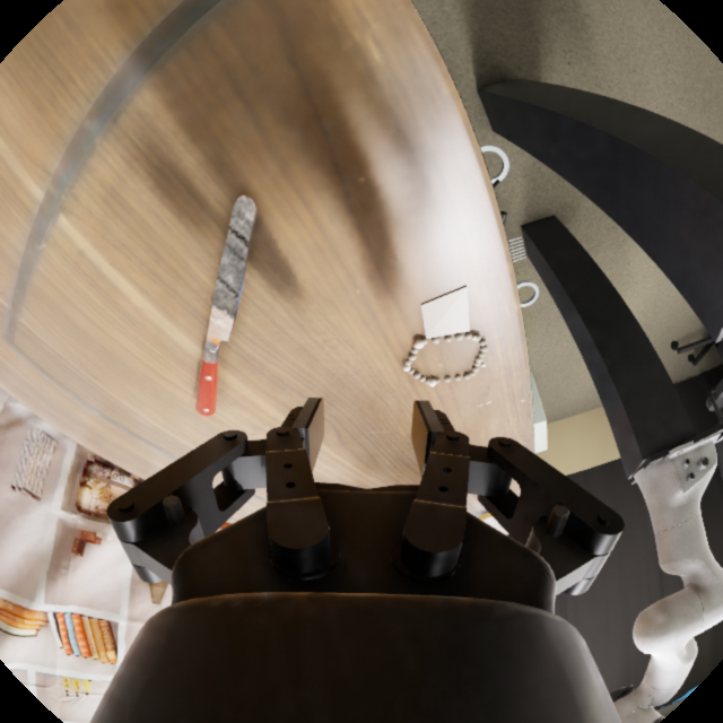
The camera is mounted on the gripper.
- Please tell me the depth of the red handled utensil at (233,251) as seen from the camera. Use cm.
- about 15.3 cm
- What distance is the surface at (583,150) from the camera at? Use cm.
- about 32.8 cm
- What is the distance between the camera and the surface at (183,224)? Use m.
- about 0.142 m
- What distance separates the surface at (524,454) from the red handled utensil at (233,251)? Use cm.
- about 16.1 cm
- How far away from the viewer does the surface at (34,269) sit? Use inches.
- about 6.0 in
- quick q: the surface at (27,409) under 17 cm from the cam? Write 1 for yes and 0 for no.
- 0
